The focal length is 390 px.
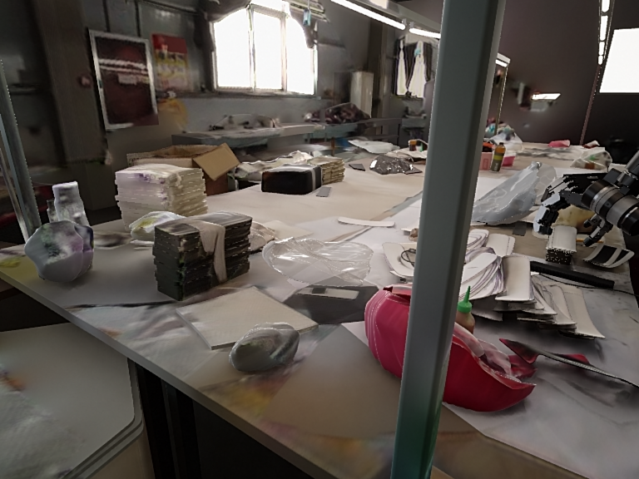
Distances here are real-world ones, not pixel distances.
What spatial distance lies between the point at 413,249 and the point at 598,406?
67.8cm

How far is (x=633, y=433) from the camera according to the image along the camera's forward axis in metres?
0.648

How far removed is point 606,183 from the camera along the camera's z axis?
3.041 ft

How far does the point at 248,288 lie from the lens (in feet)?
3.609

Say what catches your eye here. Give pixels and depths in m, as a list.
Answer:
- off-white rounded strips (520, 283): 0.993 m
- clear plastic bag (322, 270): 1.113 m
- dark grey plastic bag (399, 165): 2.842 m
- red bag (491, 389): 0.675 m

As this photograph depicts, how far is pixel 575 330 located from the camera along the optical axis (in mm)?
864

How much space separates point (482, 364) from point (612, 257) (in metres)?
0.979

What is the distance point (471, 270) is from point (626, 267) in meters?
0.633

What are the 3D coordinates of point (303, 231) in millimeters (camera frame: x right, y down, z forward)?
(-66, -32, 1593)

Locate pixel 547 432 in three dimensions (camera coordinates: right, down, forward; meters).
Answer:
(0.377, 0.321, 0.647)

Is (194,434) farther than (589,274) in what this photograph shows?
No

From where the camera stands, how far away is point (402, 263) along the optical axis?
4.113ft

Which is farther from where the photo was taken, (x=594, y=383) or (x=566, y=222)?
(x=566, y=222)

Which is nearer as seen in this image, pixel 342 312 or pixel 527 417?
pixel 527 417

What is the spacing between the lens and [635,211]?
85.7cm

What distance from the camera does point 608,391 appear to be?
0.742 m

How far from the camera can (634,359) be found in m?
0.834

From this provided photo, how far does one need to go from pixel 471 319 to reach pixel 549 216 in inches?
26.32
